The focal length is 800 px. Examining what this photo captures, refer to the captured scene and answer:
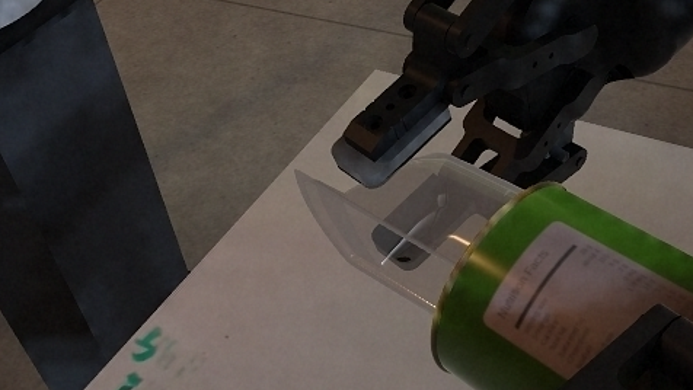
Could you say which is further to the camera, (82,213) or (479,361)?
(82,213)

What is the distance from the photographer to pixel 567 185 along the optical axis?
0.505 meters

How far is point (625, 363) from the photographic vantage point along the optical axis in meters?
0.146

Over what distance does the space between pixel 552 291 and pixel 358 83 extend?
170.4 cm

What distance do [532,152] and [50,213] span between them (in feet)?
1.743

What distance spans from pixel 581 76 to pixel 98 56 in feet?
1.724

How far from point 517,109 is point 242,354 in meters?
0.218

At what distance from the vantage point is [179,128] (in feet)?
5.981

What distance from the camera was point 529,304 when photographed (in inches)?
8.18

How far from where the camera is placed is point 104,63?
2.384ft

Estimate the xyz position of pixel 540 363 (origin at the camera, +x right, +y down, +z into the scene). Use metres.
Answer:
(0.050, 0.043, 0.204)

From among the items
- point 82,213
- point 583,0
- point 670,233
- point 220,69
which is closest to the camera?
point 583,0

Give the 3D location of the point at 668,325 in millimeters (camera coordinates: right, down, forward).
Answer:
(63, 25, 152)

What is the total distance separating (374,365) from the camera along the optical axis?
42.1cm

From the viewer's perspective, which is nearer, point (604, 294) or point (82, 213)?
point (604, 294)

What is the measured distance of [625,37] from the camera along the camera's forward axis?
12.01 inches

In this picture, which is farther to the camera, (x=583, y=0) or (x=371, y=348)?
(x=371, y=348)

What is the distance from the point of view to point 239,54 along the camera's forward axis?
2.028 meters

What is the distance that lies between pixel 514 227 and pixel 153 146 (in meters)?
1.640

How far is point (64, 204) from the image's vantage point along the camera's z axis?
2.391ft

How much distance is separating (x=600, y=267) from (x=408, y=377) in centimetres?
22.4

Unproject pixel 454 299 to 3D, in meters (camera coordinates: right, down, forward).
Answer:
(0.030, 0.029, 0.221)

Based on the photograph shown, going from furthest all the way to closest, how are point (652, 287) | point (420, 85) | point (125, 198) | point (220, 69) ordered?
point (220, 69) > point (125, 198) > point (420, 85) > point (652, 287)
